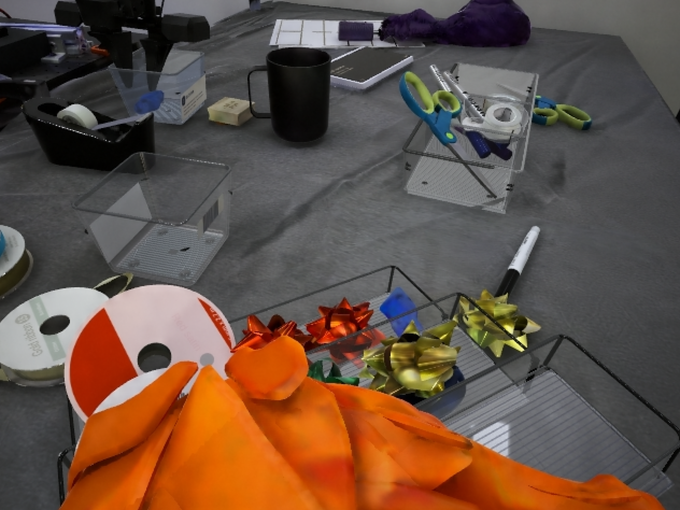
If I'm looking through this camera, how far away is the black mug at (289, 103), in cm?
60.2 cm

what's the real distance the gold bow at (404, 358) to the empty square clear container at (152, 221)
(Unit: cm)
21.9 cm

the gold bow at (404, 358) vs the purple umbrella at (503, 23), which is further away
The purple umbrella

